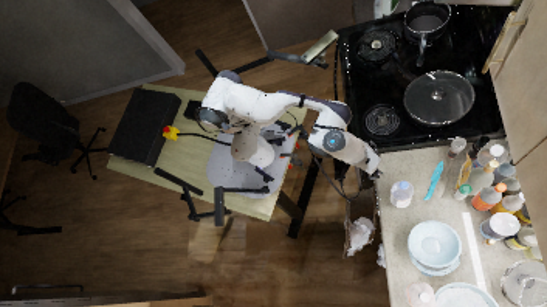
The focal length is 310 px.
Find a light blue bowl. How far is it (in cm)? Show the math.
Pixel: (434, 241)
Opposite edges: (434, 220), (434, 266)
Size in the image = 266 - 220 = 46 px
Actual size ~ 18.6 cm
Distance = focal length * actual size / size in the image = 310 * 18.6 / 46 = 125.3 cm
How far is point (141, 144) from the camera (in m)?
1.889
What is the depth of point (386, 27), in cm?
163.2
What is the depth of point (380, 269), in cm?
209.0
